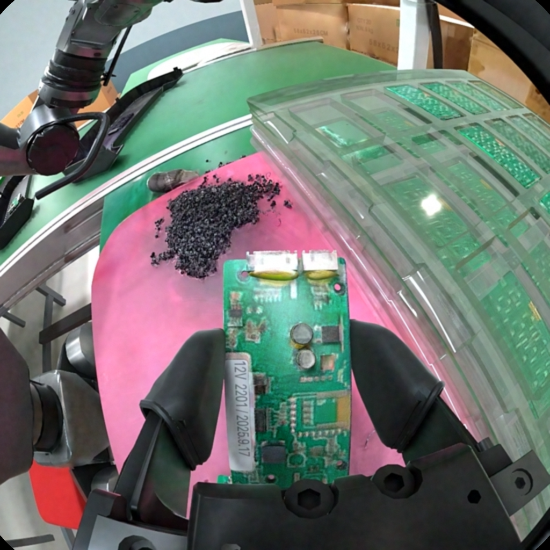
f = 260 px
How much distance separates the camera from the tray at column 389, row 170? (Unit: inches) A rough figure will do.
I'd estimate 7 in.

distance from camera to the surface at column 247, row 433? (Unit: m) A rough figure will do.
It's about 0.09 m away.

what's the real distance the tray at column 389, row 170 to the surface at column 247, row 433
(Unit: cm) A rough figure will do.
Close to 20 cm.

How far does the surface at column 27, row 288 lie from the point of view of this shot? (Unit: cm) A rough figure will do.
Looks like 38 cm.

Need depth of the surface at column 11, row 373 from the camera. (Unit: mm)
147 mm or so.

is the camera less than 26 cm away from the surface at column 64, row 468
no

